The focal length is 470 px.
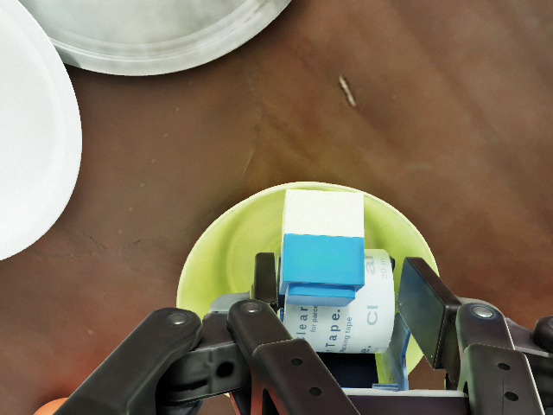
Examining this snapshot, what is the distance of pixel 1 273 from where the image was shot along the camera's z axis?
25.5 centimetres

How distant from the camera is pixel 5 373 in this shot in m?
0.275

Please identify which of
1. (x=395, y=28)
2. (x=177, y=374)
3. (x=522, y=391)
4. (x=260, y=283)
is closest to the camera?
(x=522, y=391)

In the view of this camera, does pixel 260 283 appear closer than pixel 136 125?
Yes

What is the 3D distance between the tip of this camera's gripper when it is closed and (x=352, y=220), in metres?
0.026

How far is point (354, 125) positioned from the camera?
9.25 inches

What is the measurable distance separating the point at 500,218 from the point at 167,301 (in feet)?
0.622

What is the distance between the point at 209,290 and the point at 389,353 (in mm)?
95

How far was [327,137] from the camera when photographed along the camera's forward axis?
23.6cm

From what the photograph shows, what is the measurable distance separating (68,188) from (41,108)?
4.9cm

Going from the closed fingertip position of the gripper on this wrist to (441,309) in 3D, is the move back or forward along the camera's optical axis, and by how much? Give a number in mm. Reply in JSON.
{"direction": "back", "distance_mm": 37}

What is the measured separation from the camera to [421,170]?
243 millimetres

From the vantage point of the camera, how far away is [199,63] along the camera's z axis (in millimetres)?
216

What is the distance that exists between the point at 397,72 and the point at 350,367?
14.5cm

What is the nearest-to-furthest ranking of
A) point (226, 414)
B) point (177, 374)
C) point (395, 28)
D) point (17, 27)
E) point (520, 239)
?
point (177, 374) → point (17, 27) → point (395, 28) → point (520, 239) → point (226, 414)

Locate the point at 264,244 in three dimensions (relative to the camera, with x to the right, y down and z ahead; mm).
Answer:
(-6, 20, 250)

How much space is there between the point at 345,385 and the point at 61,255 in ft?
0.535

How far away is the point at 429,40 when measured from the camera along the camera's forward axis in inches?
8.78

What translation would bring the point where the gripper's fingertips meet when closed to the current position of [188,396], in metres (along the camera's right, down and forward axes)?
(-0.044, 0.022, -0.056)

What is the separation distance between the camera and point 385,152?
0.786 ft

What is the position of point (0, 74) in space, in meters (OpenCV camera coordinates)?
(-0.131, -0.063, 0.221)

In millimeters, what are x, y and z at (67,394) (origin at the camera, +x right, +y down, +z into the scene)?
(-126, 113, 281)

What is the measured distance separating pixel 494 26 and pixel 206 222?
0.172 metres

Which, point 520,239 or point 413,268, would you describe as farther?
point 520,239

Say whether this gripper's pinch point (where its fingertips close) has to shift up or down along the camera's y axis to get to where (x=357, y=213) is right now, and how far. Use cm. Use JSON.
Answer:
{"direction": "up", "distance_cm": 2.2}

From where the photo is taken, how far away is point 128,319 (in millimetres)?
266
